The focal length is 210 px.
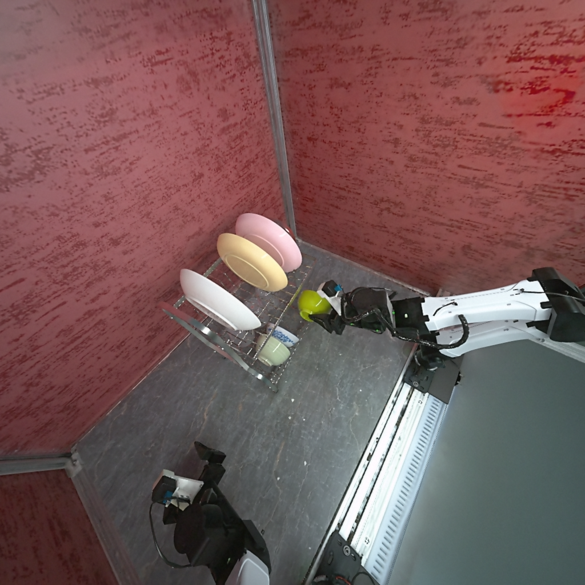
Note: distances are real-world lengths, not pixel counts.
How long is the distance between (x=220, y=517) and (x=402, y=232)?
2.962 ft

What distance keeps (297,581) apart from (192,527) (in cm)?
32.0

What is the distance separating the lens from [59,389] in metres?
0.578

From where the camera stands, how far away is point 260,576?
0.324m

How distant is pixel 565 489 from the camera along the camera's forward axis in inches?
19.50

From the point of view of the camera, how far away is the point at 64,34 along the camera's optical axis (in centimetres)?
34.2

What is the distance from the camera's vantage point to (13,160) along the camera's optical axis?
354 mm

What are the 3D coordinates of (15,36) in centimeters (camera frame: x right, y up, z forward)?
(-40.7, 37.5, 31.1)

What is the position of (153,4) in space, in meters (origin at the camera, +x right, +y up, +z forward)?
(-0.266, 0.552, 0.406)

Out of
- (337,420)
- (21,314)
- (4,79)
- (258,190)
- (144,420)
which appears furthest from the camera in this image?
(258,190)

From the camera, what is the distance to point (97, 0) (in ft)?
1.158

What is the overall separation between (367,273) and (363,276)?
2.7 centimetres

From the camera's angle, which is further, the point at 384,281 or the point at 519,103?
the point at 384,281

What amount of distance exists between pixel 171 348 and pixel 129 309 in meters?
0.269

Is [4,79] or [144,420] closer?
[4,79]

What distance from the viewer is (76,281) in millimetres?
496

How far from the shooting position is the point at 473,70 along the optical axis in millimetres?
424

